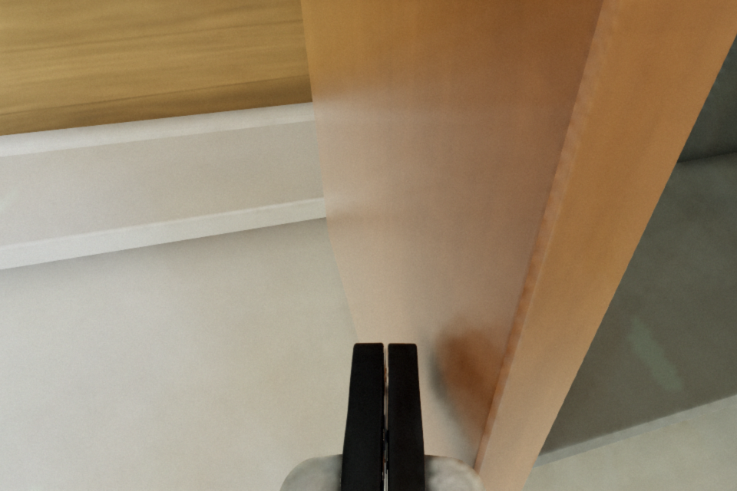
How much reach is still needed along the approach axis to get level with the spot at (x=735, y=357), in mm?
56 mm.
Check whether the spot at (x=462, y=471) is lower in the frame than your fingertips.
Yes.
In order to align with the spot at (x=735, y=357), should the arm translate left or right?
Right.
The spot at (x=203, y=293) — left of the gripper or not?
Yes.
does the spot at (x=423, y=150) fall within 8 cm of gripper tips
Yes.
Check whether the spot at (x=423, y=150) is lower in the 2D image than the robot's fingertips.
No.
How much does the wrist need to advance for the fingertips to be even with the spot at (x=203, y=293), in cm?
18.3 cm.
